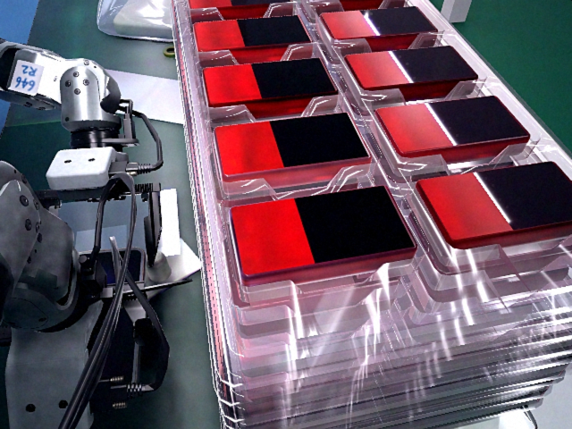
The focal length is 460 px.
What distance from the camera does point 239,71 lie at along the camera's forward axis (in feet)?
1.365

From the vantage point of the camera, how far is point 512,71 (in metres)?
0.890

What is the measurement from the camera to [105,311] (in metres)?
0.353

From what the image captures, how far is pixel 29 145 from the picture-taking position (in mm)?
708

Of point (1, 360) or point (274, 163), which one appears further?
point (1, 360)

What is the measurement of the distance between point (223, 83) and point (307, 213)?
0.535ft

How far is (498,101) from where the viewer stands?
0.398 metres

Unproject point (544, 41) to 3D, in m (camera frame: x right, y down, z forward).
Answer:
(0.541, -0.361, 0.971)

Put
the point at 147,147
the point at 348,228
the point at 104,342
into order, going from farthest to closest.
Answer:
the point at 147,147
the point at 348,228
the point at 104,342

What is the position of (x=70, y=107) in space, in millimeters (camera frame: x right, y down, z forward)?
(-206, -102, 443)

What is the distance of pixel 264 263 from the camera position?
0.917ft

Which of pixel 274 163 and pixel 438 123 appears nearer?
pixel 274 163

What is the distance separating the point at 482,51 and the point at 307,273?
840mm

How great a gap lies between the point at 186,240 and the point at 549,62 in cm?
79.6

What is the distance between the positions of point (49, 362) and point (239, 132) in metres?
0.207

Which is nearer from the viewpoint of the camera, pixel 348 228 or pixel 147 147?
pixel 348 228

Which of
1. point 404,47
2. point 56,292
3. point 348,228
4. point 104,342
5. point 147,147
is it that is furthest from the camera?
point 147,147

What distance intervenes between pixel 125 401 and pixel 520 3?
3.904 feet

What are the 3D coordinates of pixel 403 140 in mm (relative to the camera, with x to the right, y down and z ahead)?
(91, -57, 360)

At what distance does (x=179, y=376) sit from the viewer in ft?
1.574

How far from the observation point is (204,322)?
521 millimetres

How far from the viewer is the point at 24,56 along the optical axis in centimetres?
44.4

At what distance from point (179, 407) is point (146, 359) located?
0.065m
